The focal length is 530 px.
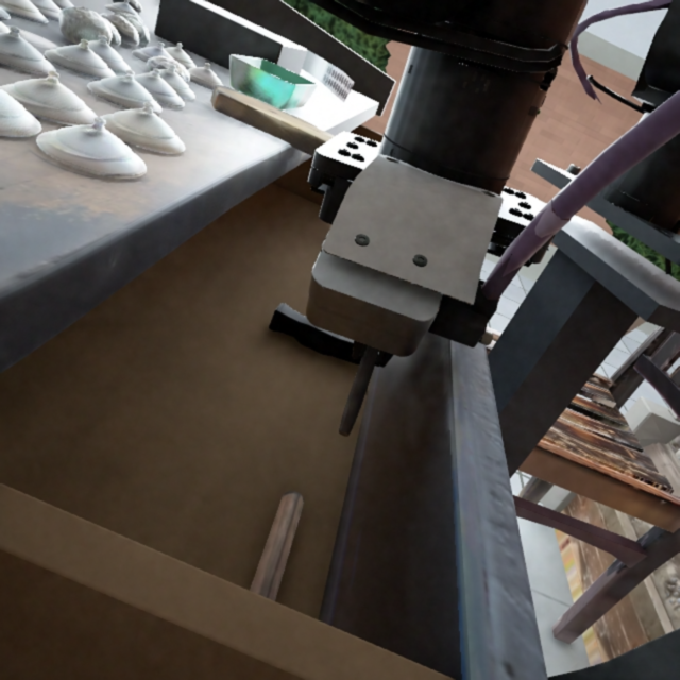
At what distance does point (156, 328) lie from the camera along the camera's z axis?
0.342 metres

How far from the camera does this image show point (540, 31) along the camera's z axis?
0.182 metres

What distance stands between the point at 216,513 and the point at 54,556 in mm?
165

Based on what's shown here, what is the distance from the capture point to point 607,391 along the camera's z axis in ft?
4.070

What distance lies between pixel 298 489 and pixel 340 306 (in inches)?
5.56

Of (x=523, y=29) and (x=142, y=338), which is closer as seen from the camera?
(x=523, y=29)

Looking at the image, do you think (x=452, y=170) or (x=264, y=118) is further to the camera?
(x=264, y=118)

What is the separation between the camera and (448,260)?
173 millimetres

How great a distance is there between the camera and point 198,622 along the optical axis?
0.085 metres

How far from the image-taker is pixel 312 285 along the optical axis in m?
0.167

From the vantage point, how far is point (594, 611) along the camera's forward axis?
42.37 inches

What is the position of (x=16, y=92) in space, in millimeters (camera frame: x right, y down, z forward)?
(-103, -79, 167)

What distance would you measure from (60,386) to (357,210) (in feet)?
0.615

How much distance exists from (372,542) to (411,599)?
0.059 meters

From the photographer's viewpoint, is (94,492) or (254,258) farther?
(254,258)

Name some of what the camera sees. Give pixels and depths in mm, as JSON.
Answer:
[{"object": "light wooden block", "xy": [247, 114], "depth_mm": 278}, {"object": "white lid", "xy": [140, 125], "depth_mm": 182}]

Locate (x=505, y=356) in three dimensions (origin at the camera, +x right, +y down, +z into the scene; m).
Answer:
(0.142, 0.014, 0.451)

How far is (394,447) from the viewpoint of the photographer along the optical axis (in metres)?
0.220
